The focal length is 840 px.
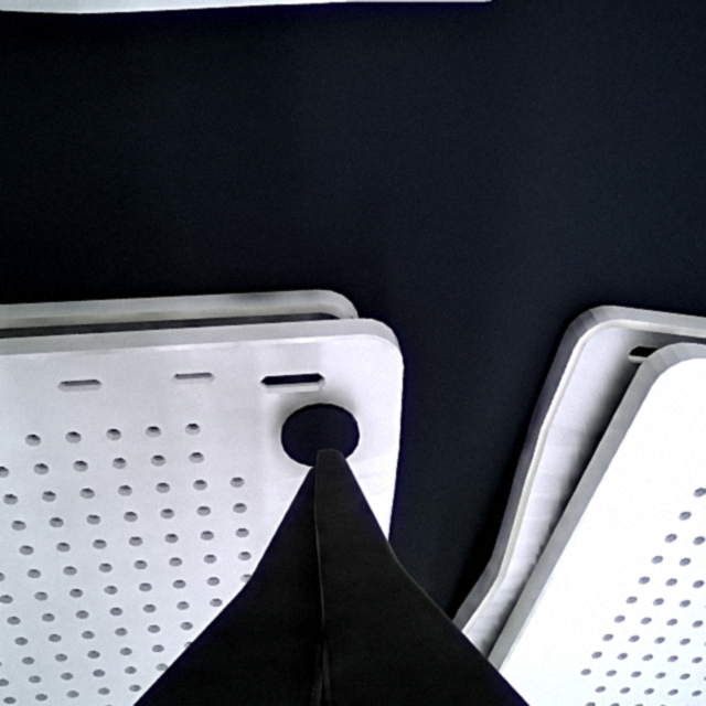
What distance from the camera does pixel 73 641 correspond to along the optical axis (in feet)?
0.49

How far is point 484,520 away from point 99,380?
79mm

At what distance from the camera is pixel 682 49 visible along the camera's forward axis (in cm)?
11.3

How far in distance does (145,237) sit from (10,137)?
0.02m

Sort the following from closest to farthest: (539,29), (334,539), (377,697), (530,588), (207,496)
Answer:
(377,697) < (334,539) < (539,29) < (207,496) < (530,588)

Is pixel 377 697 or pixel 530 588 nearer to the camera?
pixel 377 697

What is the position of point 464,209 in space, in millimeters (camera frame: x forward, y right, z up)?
(123, 16, 21)

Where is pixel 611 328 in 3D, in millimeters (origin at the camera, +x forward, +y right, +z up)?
(135, 41, 4)

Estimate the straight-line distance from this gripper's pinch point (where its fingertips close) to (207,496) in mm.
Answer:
25

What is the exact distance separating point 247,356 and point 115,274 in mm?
24

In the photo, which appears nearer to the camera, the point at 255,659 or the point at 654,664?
the point at 255,659

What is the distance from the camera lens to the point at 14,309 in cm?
12.2

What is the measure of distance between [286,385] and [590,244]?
0.05m

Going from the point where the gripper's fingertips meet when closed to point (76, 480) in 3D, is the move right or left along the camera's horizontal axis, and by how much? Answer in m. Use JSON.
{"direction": "left", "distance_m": 0.038}

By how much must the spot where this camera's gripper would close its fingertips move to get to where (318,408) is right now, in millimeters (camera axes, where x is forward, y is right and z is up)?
(3, -1, 12)

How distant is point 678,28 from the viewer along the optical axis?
112 mm

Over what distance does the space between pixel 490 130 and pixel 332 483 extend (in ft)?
0.18

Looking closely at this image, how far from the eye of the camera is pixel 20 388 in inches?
4.61

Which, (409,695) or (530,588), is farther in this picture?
(530,588)

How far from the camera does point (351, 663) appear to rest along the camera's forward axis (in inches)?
2.54

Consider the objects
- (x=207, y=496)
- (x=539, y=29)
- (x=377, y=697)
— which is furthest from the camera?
(x=207, y=496)

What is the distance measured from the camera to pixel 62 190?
115mm

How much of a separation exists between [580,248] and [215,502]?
0.07 meters

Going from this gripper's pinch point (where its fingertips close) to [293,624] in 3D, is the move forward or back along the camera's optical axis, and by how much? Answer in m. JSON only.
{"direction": "back", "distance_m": 0.044}

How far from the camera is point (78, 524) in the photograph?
13.3 cm

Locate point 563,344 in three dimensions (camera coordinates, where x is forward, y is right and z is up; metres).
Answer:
(0.137, 0.034, 0.001)

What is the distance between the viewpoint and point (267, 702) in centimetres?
6.4
